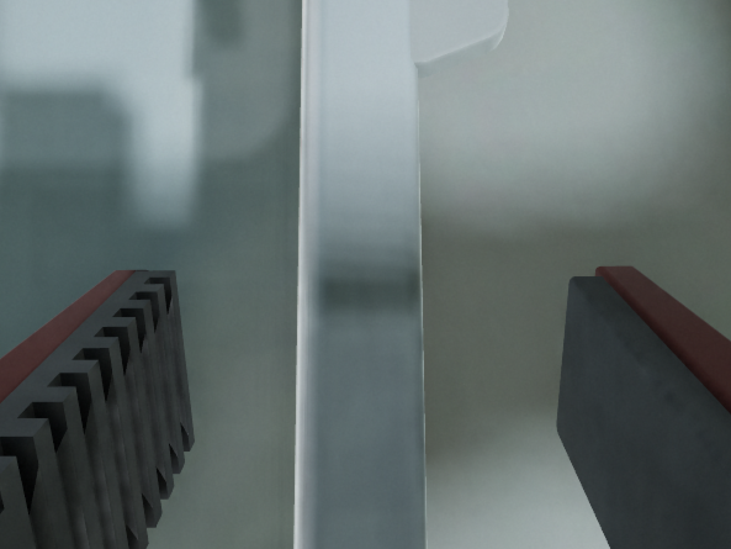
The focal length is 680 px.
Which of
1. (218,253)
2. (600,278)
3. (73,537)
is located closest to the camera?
(73,537)

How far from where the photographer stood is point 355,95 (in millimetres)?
63

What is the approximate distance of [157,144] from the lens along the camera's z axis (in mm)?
150

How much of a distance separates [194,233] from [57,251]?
0.030 metres

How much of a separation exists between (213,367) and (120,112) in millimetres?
61

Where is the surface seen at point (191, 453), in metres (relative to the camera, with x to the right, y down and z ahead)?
(-0.035, 0.036, 0.138)

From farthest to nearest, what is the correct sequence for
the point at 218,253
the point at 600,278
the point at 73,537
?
1. the point at 218,253
2. the point at 600,278
3. the point at 73,537

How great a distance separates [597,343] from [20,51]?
0.149m

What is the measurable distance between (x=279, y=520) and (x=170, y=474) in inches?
2.93

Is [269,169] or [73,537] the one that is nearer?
[73,537]

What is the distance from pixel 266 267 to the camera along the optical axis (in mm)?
144

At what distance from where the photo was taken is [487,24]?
2.55 inches

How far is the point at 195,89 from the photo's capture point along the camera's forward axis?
0.152m

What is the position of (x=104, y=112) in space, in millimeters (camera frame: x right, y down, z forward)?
(-59, -36, 152)

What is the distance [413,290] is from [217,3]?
0.122 meters

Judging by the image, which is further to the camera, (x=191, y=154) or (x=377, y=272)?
(x=191, y=154)

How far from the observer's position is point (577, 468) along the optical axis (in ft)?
0.217

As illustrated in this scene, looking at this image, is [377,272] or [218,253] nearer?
[377,272]

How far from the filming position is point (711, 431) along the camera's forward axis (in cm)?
4.1

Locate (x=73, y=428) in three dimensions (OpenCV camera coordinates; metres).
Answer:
(-0.020, 0.010, 0.045)

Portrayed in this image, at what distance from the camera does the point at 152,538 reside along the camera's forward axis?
0.442ft

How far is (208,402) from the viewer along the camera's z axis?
5.48 inches

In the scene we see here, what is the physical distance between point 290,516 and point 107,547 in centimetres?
8.7
